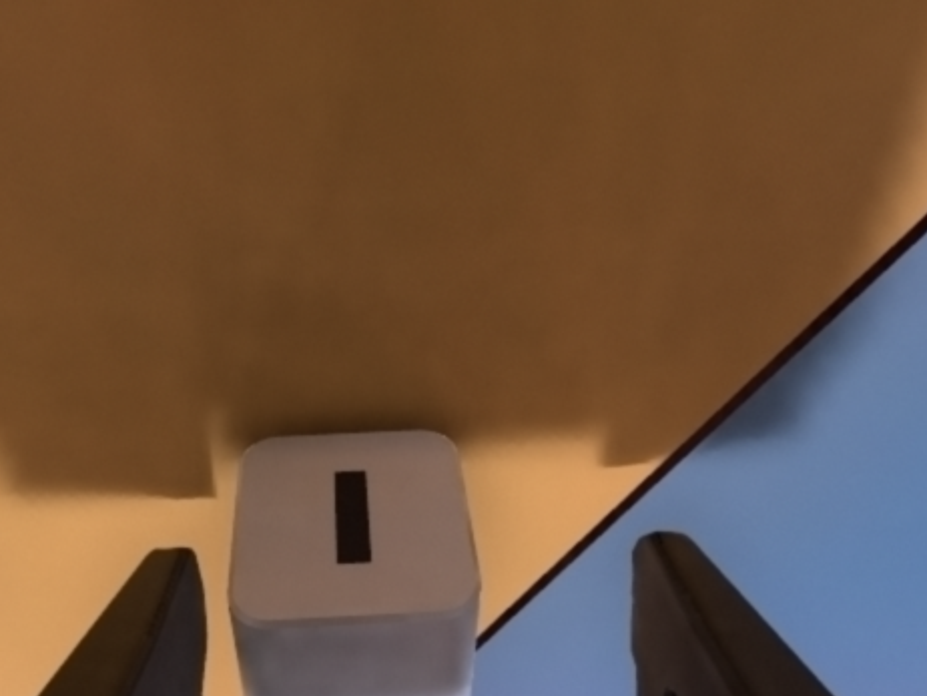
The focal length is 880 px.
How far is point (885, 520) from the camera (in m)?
0.122
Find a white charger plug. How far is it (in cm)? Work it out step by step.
Position in the image: (334, 602)
Opposite edges: (228, 612), (479, 600)
Size in pixels = sqrt((479 - 228)**2 + (612 - 600)**2) = 251 px
Real size ~ 2.5 cm
Distance from the camera = focal length * real size / size in pixels = 880 * 2.5 / 251 = 8.8 cm
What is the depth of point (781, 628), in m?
0.136
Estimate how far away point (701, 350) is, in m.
0.102
